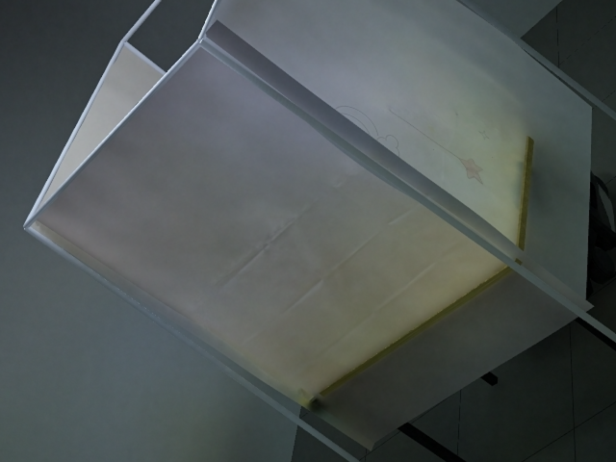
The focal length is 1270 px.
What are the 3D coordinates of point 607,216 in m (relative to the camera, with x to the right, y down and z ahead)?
(1.139, -0.057, 4.843)

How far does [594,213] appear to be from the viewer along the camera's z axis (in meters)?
4.755

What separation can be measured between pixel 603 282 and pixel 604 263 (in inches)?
2.83

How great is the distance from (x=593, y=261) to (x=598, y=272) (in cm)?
4.6

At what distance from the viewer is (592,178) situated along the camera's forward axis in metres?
4.922

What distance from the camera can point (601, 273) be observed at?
467.9 cm

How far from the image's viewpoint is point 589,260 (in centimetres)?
465.3

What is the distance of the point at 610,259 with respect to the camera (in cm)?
475.7

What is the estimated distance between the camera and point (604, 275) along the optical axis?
468.3 centimetres

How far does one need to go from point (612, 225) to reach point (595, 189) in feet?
0.509

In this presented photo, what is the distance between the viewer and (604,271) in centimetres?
468.2

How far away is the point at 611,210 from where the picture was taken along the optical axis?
4929 millimetres

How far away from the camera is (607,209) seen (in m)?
4.880

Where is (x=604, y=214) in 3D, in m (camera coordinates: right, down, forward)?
(1.126, -0.064, 4.832)

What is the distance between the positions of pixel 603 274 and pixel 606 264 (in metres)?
0.055

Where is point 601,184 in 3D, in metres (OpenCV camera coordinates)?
(1.171, -0.187, 5.094)
